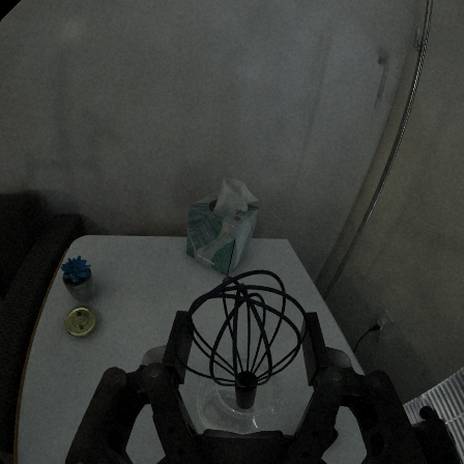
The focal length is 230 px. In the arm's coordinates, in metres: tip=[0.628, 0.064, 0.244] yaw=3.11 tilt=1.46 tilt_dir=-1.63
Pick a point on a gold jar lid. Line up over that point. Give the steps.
Gold jar lid: at (76, 320)
Going straight down, the gripper lands at: (214, 404)
Gap right in the image ≈ -0.262 m
Gap up in the image ≈ 0.083 m
Image right, in the arm's axes = (cos(yaw), sin(yaw)) = (cos(3.11), sin(3.11)) = (-1.000, 0.032)
Image up, in the arm's axes = (-sin(yaw), cos(yaw)) = (-0.032, -1.000)
Move = gap right * image right + gap up * image up = -0.262 * (-1.000, 0.032) + 0.083 * (-0.032, -1.000) = (0.259, -0.091) m
Target = tip + move = (0.628, 0.064) + (0.259, -0.091) = (0.887, -0.027) m
Length of the move = sqrt(0.259^2 + (-0.091)^2) = 0.275 m
Lined up to begin with (within 0.02 m)? 0.275 >= 0.02, so no
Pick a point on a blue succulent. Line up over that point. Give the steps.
Blue succulent: at (84, 284)
Going straight down, the gripper lands at: (214, 404)
Gap right in the image ≈ -0.258 m
Gap up in the image ≈ 0.138 m
Image right, in the arm's axes = (cos(yaw), sin(yaw)) = (cos(3.11), sin(3.11)) = (-1.000, 0.032)
Image up, in the arm's axes = (-sin(yaw), cos(yaw)) = (-0.032, -1.000)
Move = gap right * image right + gap up * image up = -0.258 * (-1.000, 0.032) + 0.138 * (-0.032, -1.000) = (0.254, -0.146) m
Target = tip + move = (0.628, 0.064) + (0.254, -0.146) = (0.882, -0.082) m
Length of the move = sqrt(0.254^2 + (-0.146)^2) = 0.293 m
Lined up to begin with (within 0.02 m)? 0.293 >= 0.02, so no
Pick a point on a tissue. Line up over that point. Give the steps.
Tissue: at (232, 200)
Going straight down, the gripper lands at: (214, 404)
Gap right in the image ≈ -0.018 m, after correcting for the viewing angle (in raw pixels, the point is right of the landing spot)
Gap up in the image ≈ 0.339 m
Image right, in the arm's axes = (cos(yaw), sin(yaw)) = (cos(3.11), sin(3.11)) = (-1.000, 0.032)
Image up, in the arm's axes = (-sin(yaw), cos(yaw)) = (-0.032, -1.000)
Move = gap right * image right + gap up * image up = -0.018 * (-1.000, 0.032) + 0.339 * (-0.032, -1.000) = (0.007, -0.340) m
Target = tip + move = (0.628, 0.064) + (0.007, -0.340) = (0.635, -0.276) m
Length of the move = sqrt(0.007^2 + (-0.340)^2) = 0.340 m
Lined up to begin with (within 0.02 m)? 0.340 >= 0.02, so no
